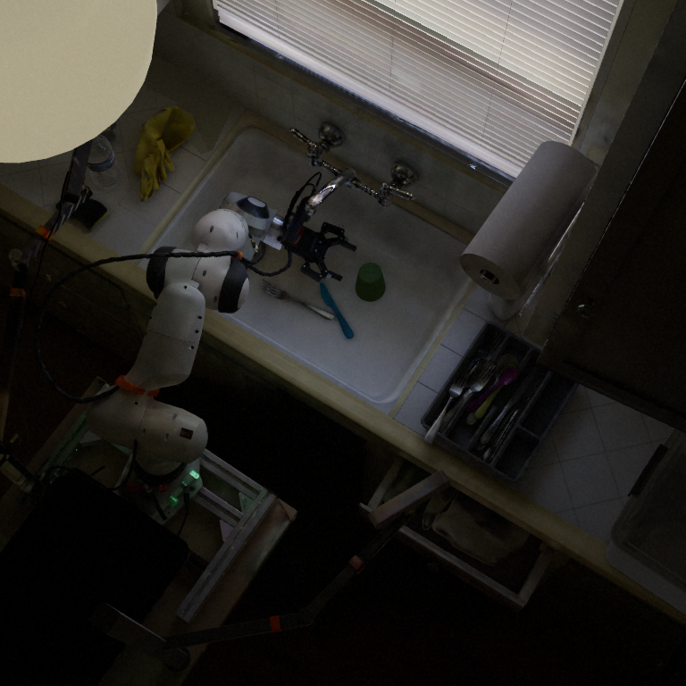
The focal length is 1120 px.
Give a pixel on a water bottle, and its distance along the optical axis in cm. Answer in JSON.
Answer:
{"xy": [101, 166], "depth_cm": 267.8}

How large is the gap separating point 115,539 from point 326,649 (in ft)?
3.57

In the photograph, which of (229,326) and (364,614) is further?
(364,614)

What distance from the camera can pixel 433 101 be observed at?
235.4cm

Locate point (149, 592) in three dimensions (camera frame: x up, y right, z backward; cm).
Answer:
(-53.2, -41.2, -237.7)

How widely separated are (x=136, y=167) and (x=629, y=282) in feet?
4.64

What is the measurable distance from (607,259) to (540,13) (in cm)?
47.5

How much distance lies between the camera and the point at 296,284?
2.89 m

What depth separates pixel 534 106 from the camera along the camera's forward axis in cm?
216.6

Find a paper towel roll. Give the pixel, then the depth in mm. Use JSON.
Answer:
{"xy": [530, 209], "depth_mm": 2041}

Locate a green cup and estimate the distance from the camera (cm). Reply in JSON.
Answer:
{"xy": [365, 283], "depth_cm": 279.8}

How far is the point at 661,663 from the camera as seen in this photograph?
2.46 metres

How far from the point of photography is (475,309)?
8.768ft

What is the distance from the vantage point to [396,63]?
231.9cm

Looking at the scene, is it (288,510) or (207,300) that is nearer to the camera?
(207,300)

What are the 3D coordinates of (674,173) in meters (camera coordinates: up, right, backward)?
(0.223, 0.437, -1.468)

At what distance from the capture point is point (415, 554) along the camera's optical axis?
11.087 ft

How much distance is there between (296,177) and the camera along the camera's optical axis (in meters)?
2.93

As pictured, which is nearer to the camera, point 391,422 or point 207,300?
point 207,300

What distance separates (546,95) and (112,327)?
1.53m
